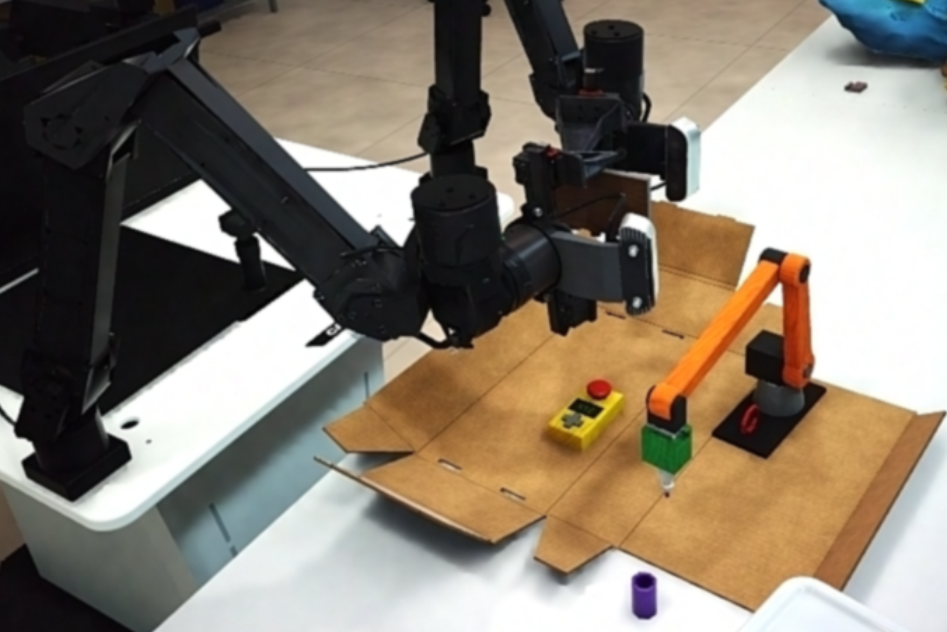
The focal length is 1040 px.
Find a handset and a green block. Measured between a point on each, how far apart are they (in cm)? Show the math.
Handset: at (591, 409), depth ≈ 94.3 cm
Green block: at (670, 456), depth ≈ 78.1 cm
Difference in the image plane ≈ 4.8 cm
Depth difference = 94.3 − 78.1 = 16.2 cm
Distance = √(difference in the image plane² + depth difference²) = √(4.8² + 16.2²) = 16.9 cm
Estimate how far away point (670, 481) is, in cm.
80.9
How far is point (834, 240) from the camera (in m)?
1.21
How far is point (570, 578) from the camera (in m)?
0.80
